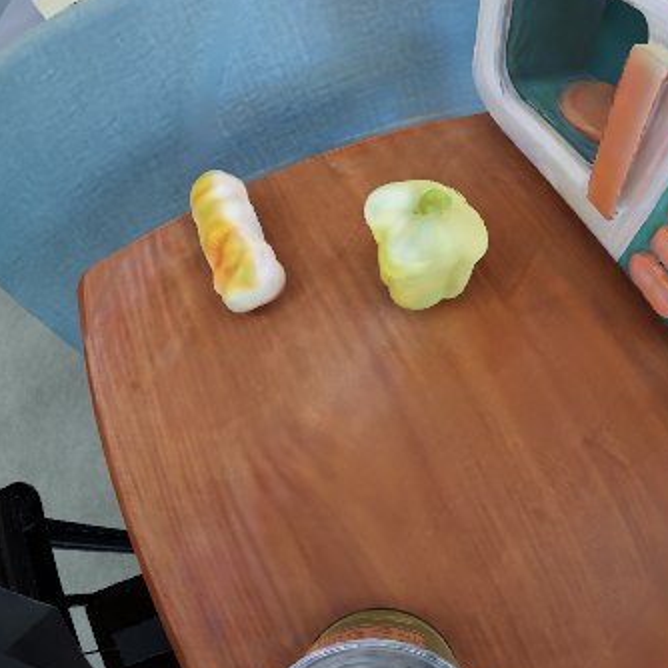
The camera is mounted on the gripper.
How far from the camera would you say point (211, 307) is?
a. 25.1 centimetres
b. 50.3 centimetres
Answer: a
From the camera, how far is the yellow bell pepper at (429, 237)?
a. 18.4 centimetres
b. 27.5 centimetres
c. 12.3 centimetres
Answer: a
Looking at this photo, is point (241, 235) or point (231, 137) farther from where the picture was taken?
a. point (231, 137)
b. point (241, 235)
Answer: a
Where along the depth axis is the bread roll at (229, 217), counting from the camera?
a. 24.0 centimetres
b. 11.0 centimetres
Answer: a
Which has the larger distance to the camera, point (439, 661) or point (103, 317)?
a. point (439, 661)
b. point (103, 317)
Answer: b
I want the one farther from the camera, point (157, 337) or point (153, 489).
a. point (157, 337)
b. point (153, 489)
Answer: a
Can you measure the yellow bell pepper at (429, 237) to the bread roll at (229, 217)?
a. 4.0 centimetres
b. 6.6 centimetres
c. 11.1 centimetres
Answer: c
